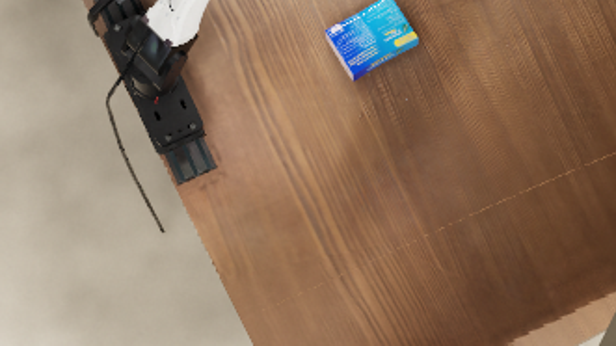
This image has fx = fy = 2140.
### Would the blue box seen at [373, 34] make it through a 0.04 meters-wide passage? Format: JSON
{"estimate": false}

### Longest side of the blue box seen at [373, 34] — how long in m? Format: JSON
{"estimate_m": 0.12}

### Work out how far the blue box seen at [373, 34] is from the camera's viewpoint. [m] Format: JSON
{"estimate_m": 3.13}

